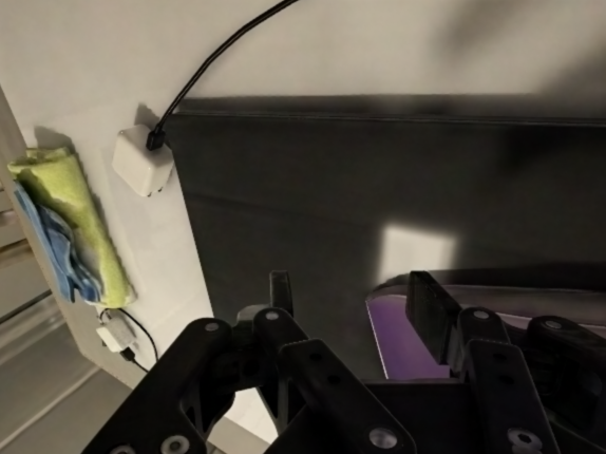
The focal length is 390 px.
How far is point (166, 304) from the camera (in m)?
0.478
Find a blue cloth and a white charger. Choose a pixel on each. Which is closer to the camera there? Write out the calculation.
Blue cloth: pixel (88, 285), depth: about 49.8 cm
White charger: pixel (126, 157), depth: about 32.8 cm
Depths: 32.8 < 49.8
Answer: white charger
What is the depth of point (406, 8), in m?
0.185
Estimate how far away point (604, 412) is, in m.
0.101
